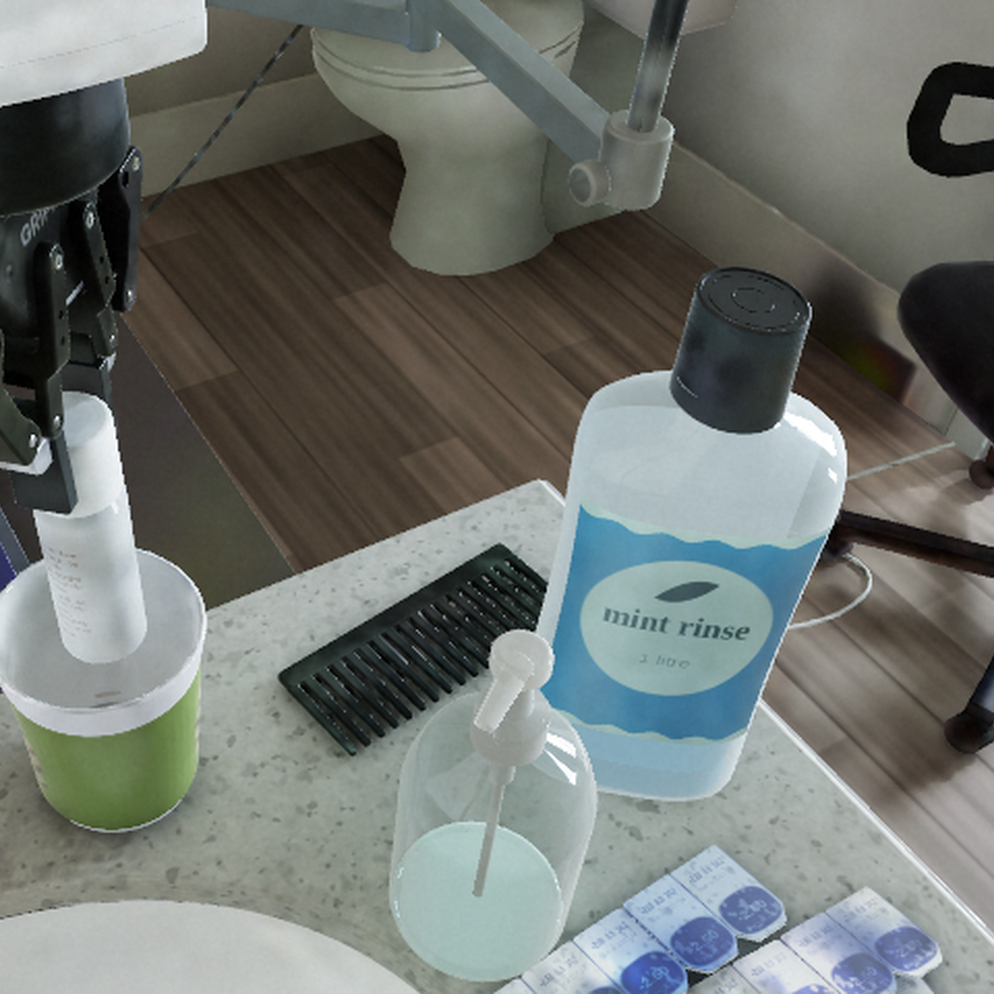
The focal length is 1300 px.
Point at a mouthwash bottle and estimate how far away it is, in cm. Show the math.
Location: (661, 506)
Opposite edges: (552, 563), (792, 612)
Apparent span = sqrt((792 - 552)^2 + (612 - 563)^2) = 245 px
Physical span: about 9.6 cm
Depth = focal length * physical span / apparent span = 1300 * 9.6 / 245 = 50.9 cm
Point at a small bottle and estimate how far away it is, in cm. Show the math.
Location: (96, 595)
Opposite edges: (49, 587), (138, 567)
Apparent span = sqrt((138 - 49)^2 + (587 - 567)^2) = 91 px
Physical span: about 3.5 cm
Depth = focal length * physical span / apparent span = 1300 * 3.5 / 91 = 50.0 cm
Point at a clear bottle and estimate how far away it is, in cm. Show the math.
Location: (518, 767)
Opposite edges: (397, 795), (596, 815)
Apparent span = sqrt((596 - 397)^2 + (815 - 795)^2) = 200 px
Physical span: about 7.5 cm
Depth = focal length * physical span / apparent span = 1300 * 7.5 / 200 = 48.8 cm
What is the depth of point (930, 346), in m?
1.614
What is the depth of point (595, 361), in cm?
234.2
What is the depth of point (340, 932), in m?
0.571
